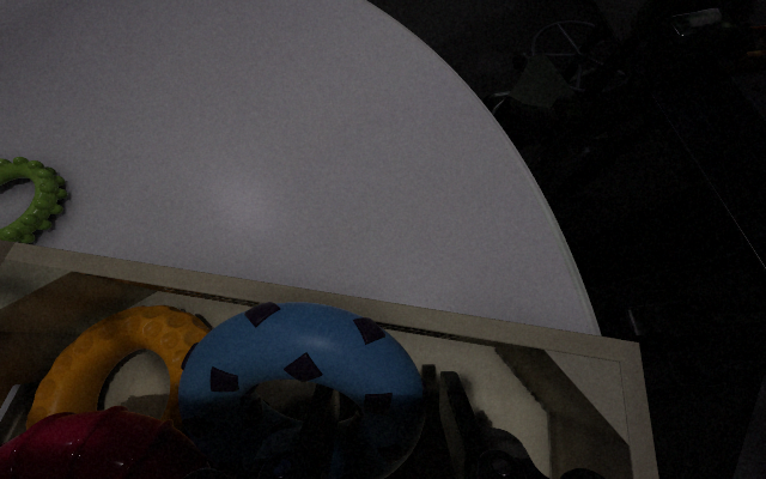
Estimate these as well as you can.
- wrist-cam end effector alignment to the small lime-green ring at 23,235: left 23.1 cm, up 5.6 cm
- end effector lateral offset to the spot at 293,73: left 7.8 cm
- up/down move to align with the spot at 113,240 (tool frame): up 5.2 cm
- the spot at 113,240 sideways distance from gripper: left 18.1 cm
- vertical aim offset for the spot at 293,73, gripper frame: up 18.0 cm
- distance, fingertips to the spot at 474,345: 6.0 cm
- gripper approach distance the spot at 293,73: 14.7 cm
